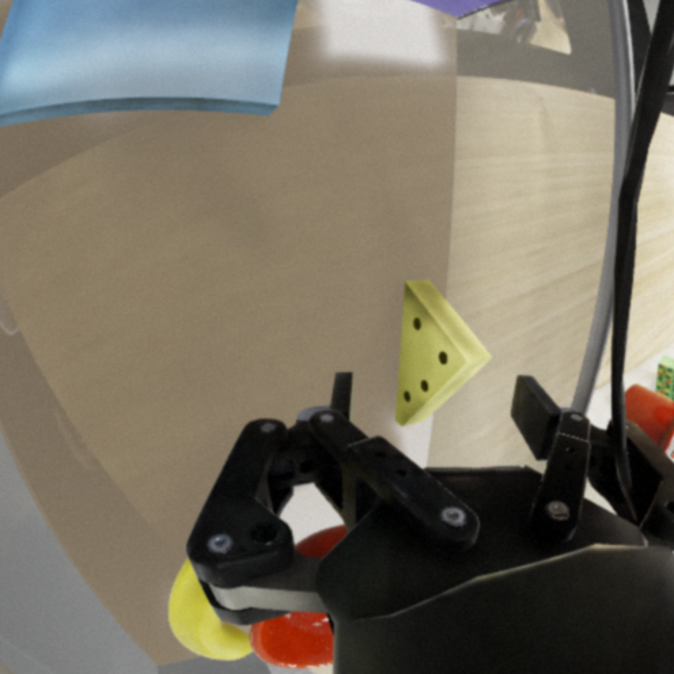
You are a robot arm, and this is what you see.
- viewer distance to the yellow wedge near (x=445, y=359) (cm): 19.3
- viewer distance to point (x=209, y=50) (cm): 12.5
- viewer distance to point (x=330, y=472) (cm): 12.0
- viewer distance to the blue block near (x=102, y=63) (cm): 10.9
